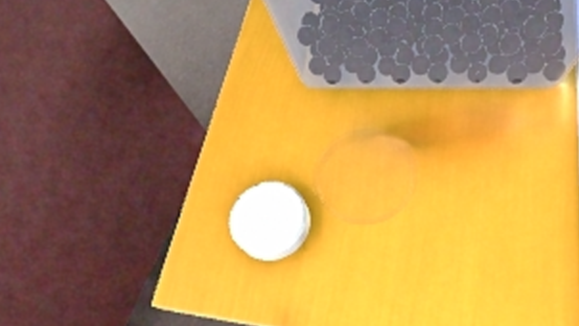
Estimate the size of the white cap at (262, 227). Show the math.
Actual size ≈ 5.2 cm
Edge pixels: (241, 249), (298, 192)
Size in the image = √((298 − 241)² + (249 − 192)²) = 81 px
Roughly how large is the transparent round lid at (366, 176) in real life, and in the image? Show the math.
Actual size ≈ 6.9 cm
Edge pixels: (312, 176), (417, 176)
Size in the image = 417 − 312 = 105 px
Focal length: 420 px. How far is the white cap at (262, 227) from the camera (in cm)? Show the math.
Distance from the camera = focal length × actual size / size in the image = 420 × 5.2 / 81 = 27.0 cm
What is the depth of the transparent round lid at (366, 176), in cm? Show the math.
Distance from the camera = focal length × actual size / size in the image = 420 × 6.9 / 105 = 27.6 cm
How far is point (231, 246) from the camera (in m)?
0.282
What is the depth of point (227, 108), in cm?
32.4
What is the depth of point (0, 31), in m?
0.393
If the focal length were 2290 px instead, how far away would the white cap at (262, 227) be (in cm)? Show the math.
Distance from the camera = focal length × actual size / size in the image = 2290 × 5.2 / 81 = 147.0 cm
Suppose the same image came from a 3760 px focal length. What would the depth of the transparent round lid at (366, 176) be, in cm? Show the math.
Distance from the camera = focal length × actual size / size in the image = 3760 × 6.9 / 105 = 247.1 cm
